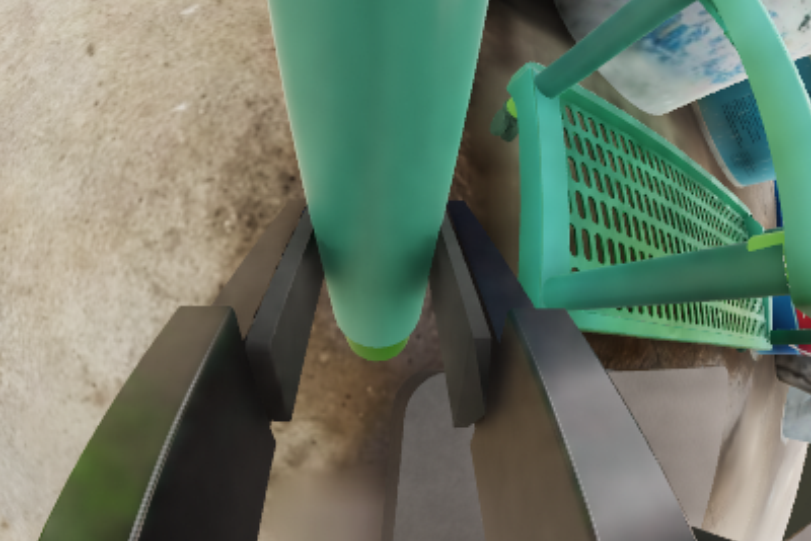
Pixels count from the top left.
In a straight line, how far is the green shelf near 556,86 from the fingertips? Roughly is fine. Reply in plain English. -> From the fingertips, the distance to the green shelf near 556,86 comes to 10in.
